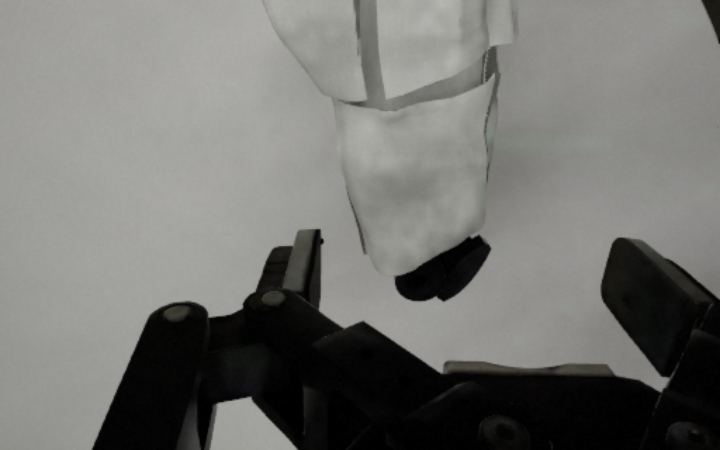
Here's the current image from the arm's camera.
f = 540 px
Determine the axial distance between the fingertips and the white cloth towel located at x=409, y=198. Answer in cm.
About 5.7 centimeters along the axis.
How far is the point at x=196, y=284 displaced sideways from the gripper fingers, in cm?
From here, 19.6 centimeters to the left.
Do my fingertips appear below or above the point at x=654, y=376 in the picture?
The fingertips appear above the point at x=654, y=376 in the picture.
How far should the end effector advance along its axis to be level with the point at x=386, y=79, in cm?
It's 5.6 centimeters.
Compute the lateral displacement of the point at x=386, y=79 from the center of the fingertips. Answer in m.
Maybe 0.021 meters to the left.
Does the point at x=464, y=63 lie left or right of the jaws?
Right.
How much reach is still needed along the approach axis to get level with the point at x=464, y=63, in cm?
Around 6.3 centimeters forward.
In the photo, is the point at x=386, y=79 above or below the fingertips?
In the photo, the point at x=386, y=79 is above the fingertips.
